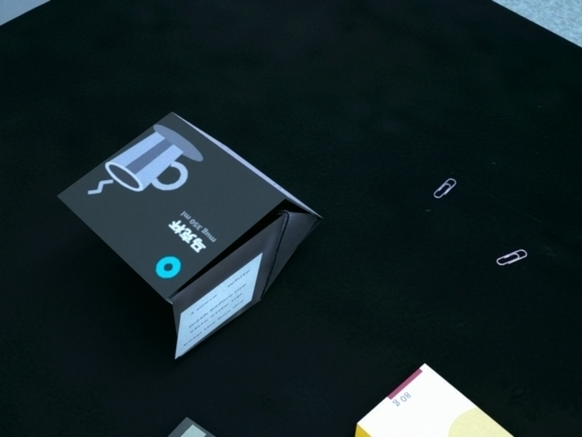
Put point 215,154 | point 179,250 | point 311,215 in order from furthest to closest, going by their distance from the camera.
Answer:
point 311,215
point 215,154
point 179,250

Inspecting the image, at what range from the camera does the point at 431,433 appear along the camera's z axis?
0.60m

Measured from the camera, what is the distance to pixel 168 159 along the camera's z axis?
61.9 cm

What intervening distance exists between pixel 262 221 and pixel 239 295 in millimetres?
71

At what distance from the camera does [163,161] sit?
2.029 feet

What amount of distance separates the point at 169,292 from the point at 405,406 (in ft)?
0.56

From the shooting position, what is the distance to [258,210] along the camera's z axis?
59.8 cm

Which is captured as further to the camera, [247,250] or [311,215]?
[311,215]

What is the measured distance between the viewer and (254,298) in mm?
670

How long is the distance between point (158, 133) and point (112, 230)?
8.0 cm

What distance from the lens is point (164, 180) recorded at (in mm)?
610

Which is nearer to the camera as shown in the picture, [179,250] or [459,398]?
[179,250]

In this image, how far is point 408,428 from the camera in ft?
1.97

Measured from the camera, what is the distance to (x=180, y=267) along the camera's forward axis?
57.4 cm

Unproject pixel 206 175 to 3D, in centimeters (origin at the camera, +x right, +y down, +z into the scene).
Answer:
(-5.4, -2.7, 61.3)

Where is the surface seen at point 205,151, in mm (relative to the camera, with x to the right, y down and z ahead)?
(-56, -44, 624)

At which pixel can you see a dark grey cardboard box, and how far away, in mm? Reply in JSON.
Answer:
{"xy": [159, 198], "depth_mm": 602}

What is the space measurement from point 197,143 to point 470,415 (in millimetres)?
250
